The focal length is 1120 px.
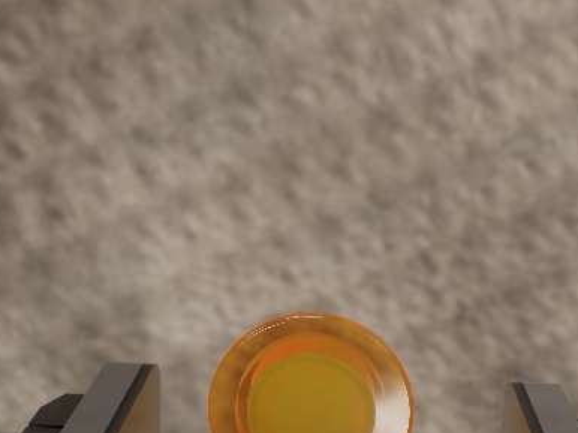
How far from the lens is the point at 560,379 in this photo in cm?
16.7

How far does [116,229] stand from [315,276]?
3.0 centimetres

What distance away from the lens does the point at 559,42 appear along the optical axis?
15.5 centimetres

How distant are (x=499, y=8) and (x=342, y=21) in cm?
2.2

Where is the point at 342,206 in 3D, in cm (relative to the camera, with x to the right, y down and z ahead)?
(0.8, -0.2, 16.2)

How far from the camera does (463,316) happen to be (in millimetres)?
165

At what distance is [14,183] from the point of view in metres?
0.16

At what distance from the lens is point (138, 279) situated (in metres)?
0.17

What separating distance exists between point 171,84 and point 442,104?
0.04 metres

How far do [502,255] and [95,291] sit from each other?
6.0 cm

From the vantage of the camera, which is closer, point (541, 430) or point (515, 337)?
point (541, 430)

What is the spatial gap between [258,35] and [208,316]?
42 millimetres

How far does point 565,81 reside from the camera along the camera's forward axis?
156 mm

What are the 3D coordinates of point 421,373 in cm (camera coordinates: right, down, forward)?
(2.0, 2.4, 16.8)

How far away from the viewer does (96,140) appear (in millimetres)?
162

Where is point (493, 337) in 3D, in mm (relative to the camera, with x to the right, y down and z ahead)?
(30, 18, 166)

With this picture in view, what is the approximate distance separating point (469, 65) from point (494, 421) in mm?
54

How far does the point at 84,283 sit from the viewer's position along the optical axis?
0.548ft

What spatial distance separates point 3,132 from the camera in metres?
0.16

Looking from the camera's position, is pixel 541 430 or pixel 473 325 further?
pixel 473 325

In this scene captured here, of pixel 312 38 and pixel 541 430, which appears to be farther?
pixel 312 38
